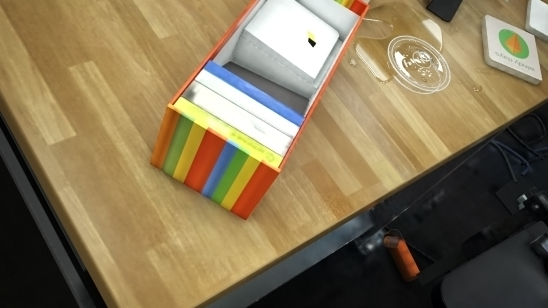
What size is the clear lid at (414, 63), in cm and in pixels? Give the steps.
True span ≈ 9.3 cm
Edge pixels: (390, 42), (443, 88)
Span in pixels = √((443 - 390)² + (88 - 42)²) = 70 px
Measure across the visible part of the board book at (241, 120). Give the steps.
True span ≈ 10.0 cm
Edge pixels: (187, 88), (288, 148)
Span in pixels = √((288 - 187)² + (148 - 88)²) = 117 px
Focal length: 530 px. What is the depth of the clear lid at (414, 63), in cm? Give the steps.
Distance from the camera = focal length · true span / span in pixels = 530 · 9.3 / 70 = 70.4 cm
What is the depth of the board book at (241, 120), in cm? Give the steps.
Distance from the camera = focal length · true span / span in pixels = 530 · 10.0 / 117 = 45.3 cm
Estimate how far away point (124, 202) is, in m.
0.48
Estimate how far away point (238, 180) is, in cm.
46.7
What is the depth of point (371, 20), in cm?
74.3
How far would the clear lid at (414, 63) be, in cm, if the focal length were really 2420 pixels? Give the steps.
Distance from the camera = focal length · true span / span in pixels = 2420 · 9.3 / 70 = 321.5 cm
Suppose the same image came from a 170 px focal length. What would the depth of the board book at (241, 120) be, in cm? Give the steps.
Distance from the camera = focal length · true span / span in pixels = 170 · 10.0 / 117 = 14.5 cm
